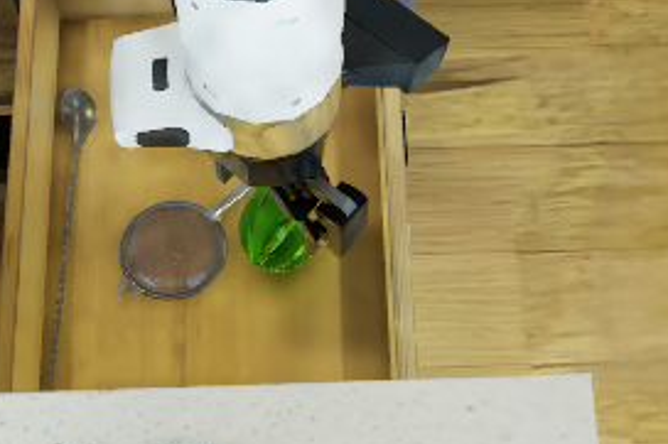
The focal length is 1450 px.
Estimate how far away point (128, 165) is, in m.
1.07
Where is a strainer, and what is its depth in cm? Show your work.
Position in the image: (180, 268)
Edge pixels: (175, 201), (198, 294)
Size in pixels = sqrt((198 - 175)^2 + (294 - 201)^2) = 96 px
Actual size ≈ 7.0 cm
Distance from the camera = focal length * actual size / size in pixels = 1450 * 7.0 / 96 = 105.7 cm
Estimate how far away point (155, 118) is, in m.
0.80
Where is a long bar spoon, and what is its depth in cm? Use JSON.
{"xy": [74, 106], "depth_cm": 108.5}
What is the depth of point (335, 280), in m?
1.04
